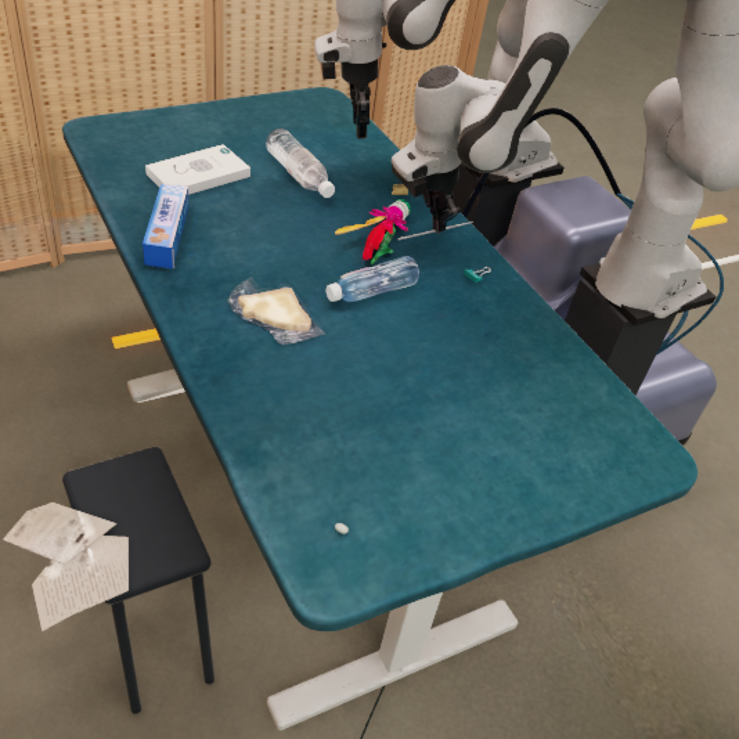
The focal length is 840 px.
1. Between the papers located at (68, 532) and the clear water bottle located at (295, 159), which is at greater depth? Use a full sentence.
Of the papers located at (68, 532) and the clear water bottle located at (295, 159), the one farther from the camera is the clear water bottle.
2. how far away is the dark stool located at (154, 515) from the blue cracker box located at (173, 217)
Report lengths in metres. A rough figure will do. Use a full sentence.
The segment joining the blue cracker box located at (173, 217) and the dark stool located at (154, 515) has a length of 0.6 m.
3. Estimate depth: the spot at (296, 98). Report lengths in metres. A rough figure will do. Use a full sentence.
The estimated depth of the spot at (296, 98) from the camera is 2.1 m.
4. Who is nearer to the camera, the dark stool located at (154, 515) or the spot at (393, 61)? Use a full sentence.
Of the dark stool located at (154, 515) and the spot at (393, 61), the lower depth value goes to the dark stool located at (154, 515).
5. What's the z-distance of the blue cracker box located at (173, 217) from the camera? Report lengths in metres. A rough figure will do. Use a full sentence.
The blue cracker box located at (173, 217) is at a depth of 1.6 m.
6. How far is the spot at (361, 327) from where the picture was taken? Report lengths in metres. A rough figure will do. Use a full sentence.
Looking through the camera, the spot at (361, 327) is about 1.5 m away.
